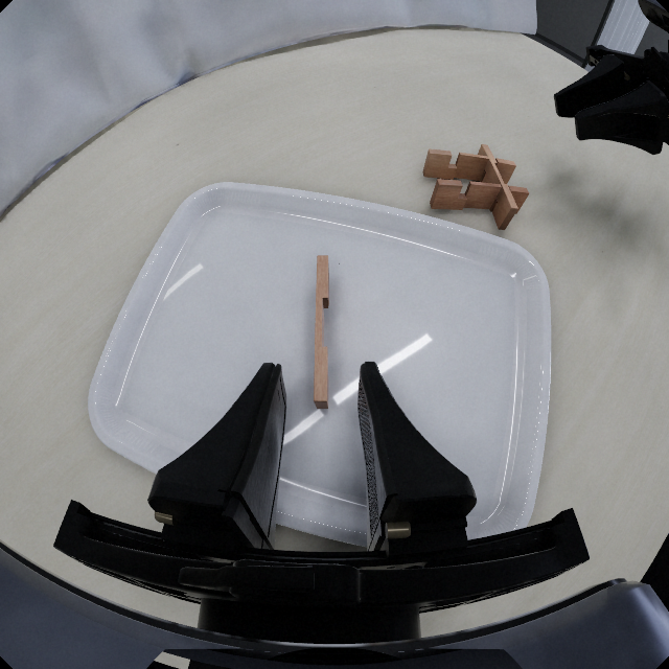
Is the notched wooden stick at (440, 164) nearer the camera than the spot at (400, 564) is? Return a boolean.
false
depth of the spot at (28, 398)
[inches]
6.3
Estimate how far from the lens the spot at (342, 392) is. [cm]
16.0
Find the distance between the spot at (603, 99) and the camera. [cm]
13.2
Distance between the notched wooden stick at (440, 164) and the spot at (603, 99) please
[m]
0.154
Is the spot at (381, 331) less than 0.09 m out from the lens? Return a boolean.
false
